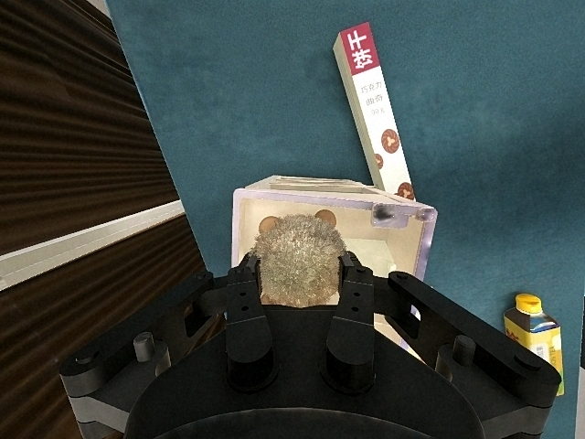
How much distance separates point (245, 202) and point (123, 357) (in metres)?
0.128

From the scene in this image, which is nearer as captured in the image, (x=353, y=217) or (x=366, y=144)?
(x=353, y=217)

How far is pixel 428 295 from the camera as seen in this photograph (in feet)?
0.286

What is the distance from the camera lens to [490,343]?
64 mm

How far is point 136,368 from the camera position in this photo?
66 millimetres

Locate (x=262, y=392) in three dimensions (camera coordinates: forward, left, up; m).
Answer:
(0.052, 0.007, -0.043)

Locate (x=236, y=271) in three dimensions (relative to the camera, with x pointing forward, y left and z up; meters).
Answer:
(0.109, 0.029, -0.027)

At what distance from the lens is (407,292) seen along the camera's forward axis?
0.091 m

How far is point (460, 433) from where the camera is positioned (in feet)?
0.142

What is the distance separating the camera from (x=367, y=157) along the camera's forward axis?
0.349 m

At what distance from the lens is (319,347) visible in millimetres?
64

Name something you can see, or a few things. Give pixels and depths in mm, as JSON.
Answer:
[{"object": "long white box", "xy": [382, 165], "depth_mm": 319}, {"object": "plush keychain", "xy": [292, 251], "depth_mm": 122}]

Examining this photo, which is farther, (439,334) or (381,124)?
(381,124)

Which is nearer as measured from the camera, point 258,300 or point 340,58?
point 258,300

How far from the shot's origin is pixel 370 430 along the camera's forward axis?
2.3 centimetres

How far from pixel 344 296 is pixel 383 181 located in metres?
0.287

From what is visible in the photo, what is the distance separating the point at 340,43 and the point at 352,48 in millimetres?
19

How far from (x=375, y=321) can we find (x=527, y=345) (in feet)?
1.498
